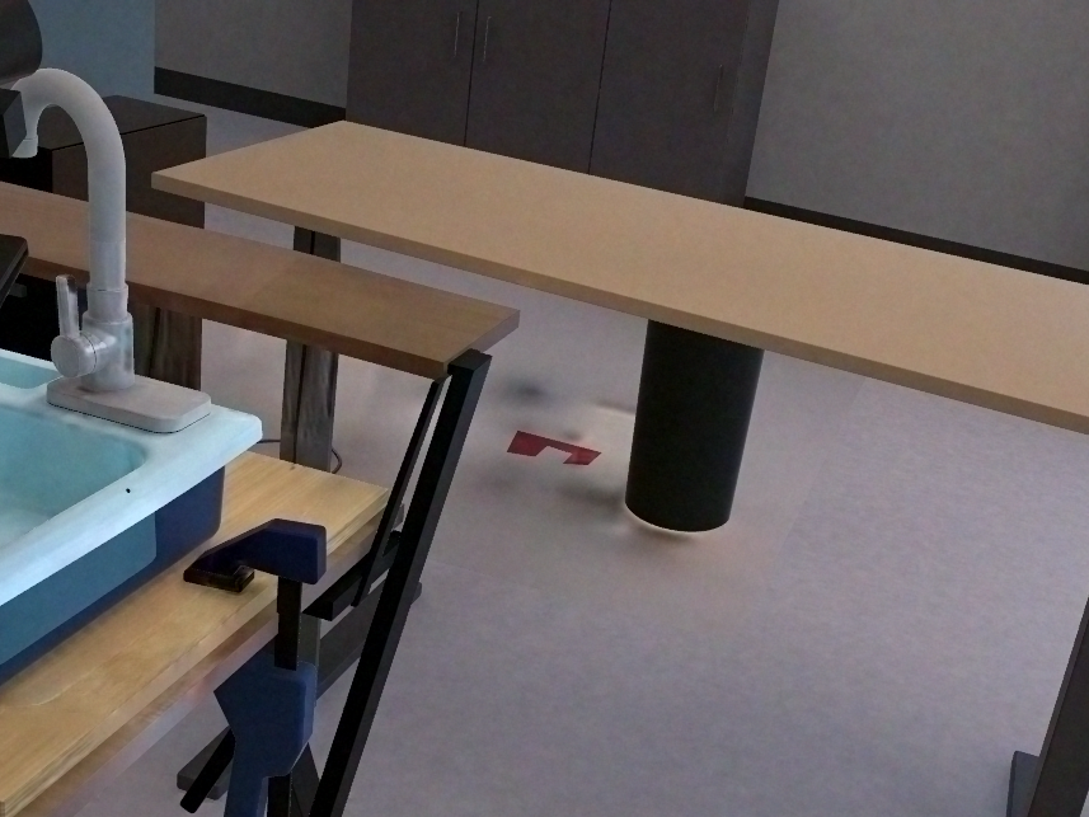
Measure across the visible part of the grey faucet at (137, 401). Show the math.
Actual span ≈ 9.0 cm
Edges: (55, 379), (201, 418)
Span in the image = √((201 − 55)² + (418 − 379)²) = 151 px
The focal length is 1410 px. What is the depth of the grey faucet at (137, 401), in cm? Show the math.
Depth = focal length × actual span / span in the image = 1410 × 9.0 / 151 = 84.0 cm
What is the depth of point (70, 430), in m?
0.806
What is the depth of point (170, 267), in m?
1.087
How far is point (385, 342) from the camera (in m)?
1.014
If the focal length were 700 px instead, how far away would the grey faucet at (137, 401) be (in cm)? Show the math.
Depth = focal length × actual span / span in the image = 700 × 9.0 / 151 = 41.7 cm
